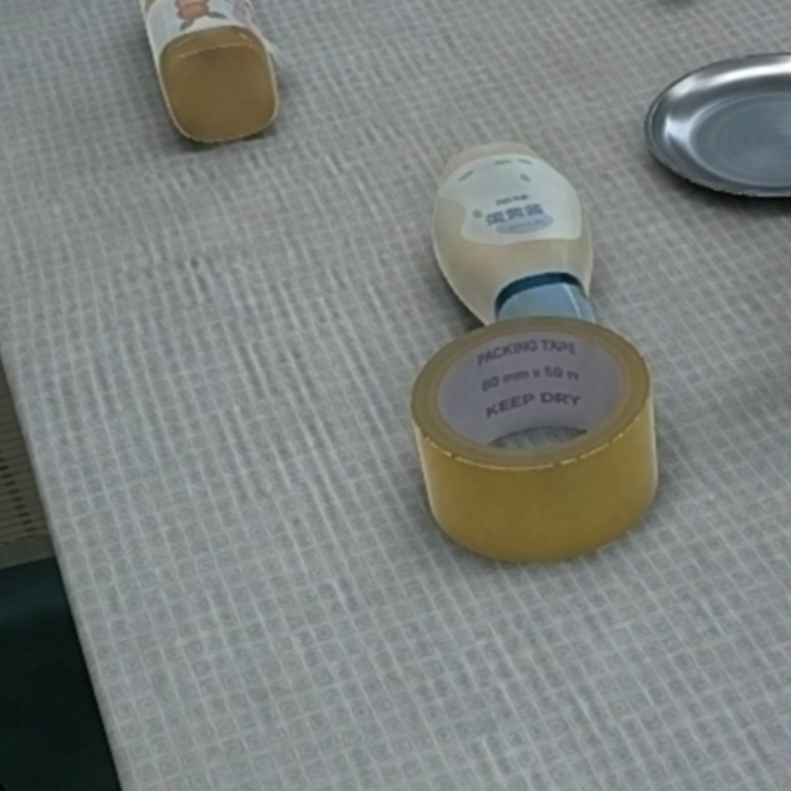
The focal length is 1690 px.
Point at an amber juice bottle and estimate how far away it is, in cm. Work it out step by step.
Pixel: (199, 89)
Endpoints: (151, 49), (256, 21)
Apparent span = sqrt((256 - 151)^2 + (49 - 21)^2) = 109 px
Physical span: about 5.8 cm
Depth = focal length * physical span / apparent span = 1690 * 5.8 / 109 = 89.9 cm
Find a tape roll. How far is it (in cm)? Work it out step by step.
Pixel: (483, 491)
Endpoints: (422, 462), (653, 415)
Apparent span = sqrt((653 - 422)^2 + (462 - 415)^2) = 236 px
Physical span: about 9.3 cm
Depth = focal length * physical span / apparent span = 1690 * 9.3 / 236 = 66.6 cm
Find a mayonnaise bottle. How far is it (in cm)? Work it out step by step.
Pixel: (481, 254)
Endpoints: (434, 249), (582, 206)
Apparent span = sqrt((582 - 434)^2 + (249 - 206)^2) = 154 px
Physical span: about 7.2 cm
Depth = focal length * physical span / apparent span = 1690 * 7.2 / 154 = 79.0 cm
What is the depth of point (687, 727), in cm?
62.1
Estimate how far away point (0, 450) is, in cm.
165.0
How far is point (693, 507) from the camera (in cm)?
70.1
